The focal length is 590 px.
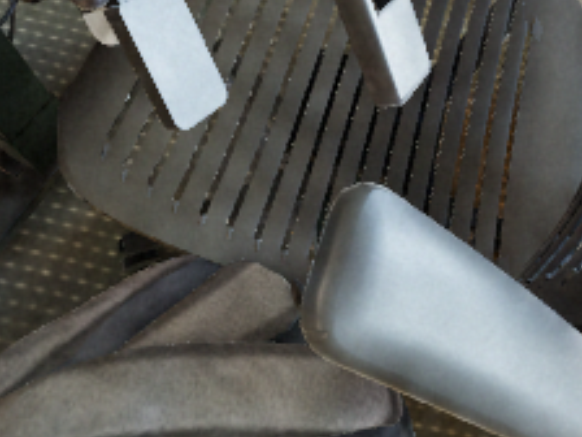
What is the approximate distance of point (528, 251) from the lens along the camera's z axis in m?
0.55

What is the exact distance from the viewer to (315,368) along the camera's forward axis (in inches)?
17.09

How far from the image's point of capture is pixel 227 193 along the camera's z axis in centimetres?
55.3

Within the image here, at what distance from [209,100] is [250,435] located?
0.952 feet

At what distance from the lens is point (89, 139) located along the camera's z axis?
556 mm

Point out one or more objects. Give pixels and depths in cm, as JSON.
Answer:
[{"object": "black chair", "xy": [367, 178], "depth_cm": 58.1}]

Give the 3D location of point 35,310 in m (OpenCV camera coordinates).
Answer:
(-0.346, 0.115, 0.944)

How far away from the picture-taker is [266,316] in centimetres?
49.6

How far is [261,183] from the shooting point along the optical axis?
0.56 m

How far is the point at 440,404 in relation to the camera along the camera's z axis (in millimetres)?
184

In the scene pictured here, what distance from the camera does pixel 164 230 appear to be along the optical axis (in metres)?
0.53

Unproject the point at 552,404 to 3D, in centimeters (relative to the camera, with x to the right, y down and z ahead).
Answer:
(9.5, 6.6, 21.3)
